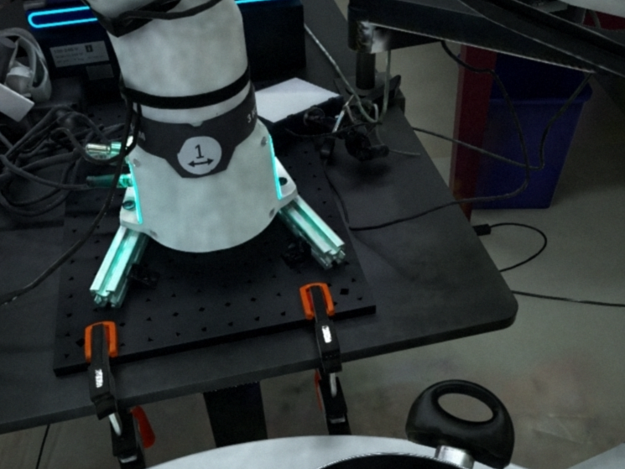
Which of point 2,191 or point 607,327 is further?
point 607,327

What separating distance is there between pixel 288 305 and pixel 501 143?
1301 millimetres

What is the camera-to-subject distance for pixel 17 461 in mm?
1424

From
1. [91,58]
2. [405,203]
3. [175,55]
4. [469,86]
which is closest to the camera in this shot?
[175,55]

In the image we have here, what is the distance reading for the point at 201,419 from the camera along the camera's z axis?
4.871ft

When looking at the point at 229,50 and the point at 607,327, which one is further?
the point at 607,327

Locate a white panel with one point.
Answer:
[293, 102]

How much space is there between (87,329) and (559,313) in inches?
52.43

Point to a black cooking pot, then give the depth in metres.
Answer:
[487,437], 0.505 metres

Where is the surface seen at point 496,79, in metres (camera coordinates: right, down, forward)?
(0.167, -0.141, 0.614)

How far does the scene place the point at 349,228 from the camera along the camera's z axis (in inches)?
29.57

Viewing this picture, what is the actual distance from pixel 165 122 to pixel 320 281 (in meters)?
0.218

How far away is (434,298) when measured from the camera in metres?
0.670

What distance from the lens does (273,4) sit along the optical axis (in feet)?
3.172

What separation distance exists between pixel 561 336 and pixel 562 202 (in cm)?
51.5

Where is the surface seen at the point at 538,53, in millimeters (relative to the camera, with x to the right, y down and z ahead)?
(162, -130, 485)

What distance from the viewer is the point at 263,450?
621 mm

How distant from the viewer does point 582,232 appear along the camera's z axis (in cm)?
188.4

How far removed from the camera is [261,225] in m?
0.682
